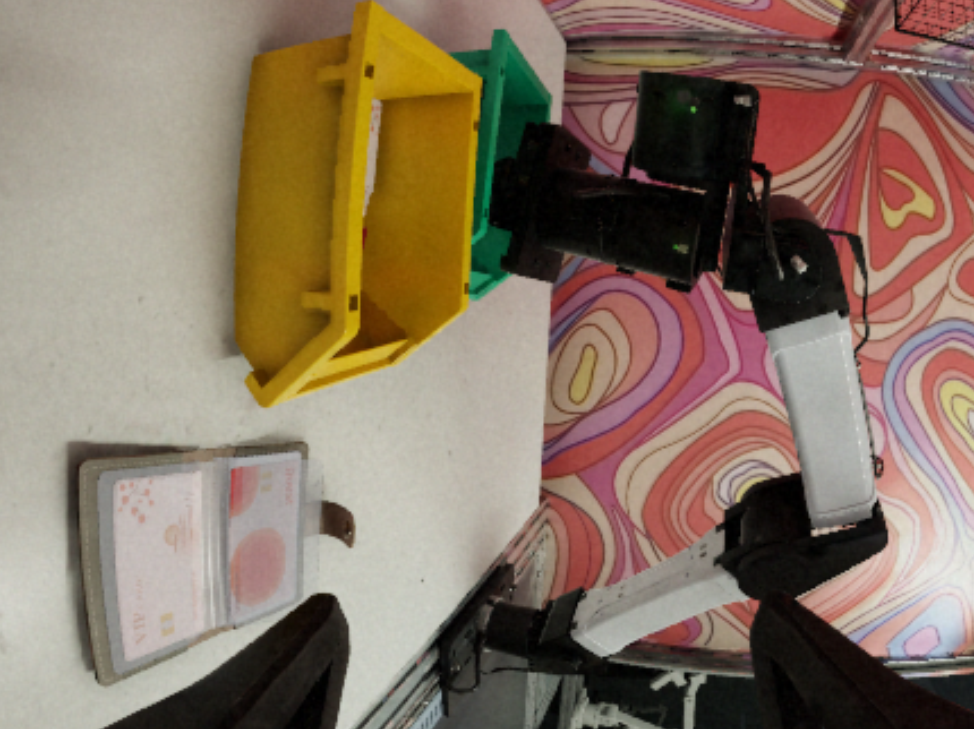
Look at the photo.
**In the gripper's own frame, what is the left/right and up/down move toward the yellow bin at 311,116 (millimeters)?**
Left: 104 mm / up: 94 mm.

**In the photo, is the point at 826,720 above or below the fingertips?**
Below.

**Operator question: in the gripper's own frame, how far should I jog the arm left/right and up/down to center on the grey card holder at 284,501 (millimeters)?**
Left: 139 mm / down: 94 mm.

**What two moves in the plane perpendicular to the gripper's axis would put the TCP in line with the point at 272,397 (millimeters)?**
Left: 123 mm / down: 26 mm.

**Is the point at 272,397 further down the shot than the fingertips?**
No.

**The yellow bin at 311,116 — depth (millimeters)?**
221 mm.

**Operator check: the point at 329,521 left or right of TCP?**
Left.

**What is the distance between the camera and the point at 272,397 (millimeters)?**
224 mm.

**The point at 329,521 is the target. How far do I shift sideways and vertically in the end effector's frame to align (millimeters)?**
Left: 136 mm / down: 141 mm.

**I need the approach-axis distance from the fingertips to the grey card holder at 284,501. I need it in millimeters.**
146 mm.

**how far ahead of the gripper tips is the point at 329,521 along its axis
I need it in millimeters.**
185 mm.

